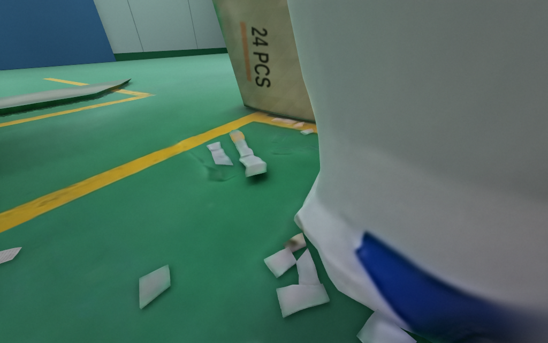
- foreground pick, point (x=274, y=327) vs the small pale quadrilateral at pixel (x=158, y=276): point (x=274, y=327)
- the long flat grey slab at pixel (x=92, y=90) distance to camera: 92.2 centimeters
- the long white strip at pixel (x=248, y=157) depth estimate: 34.6 centimeters
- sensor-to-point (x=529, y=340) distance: 10.0 centimeters
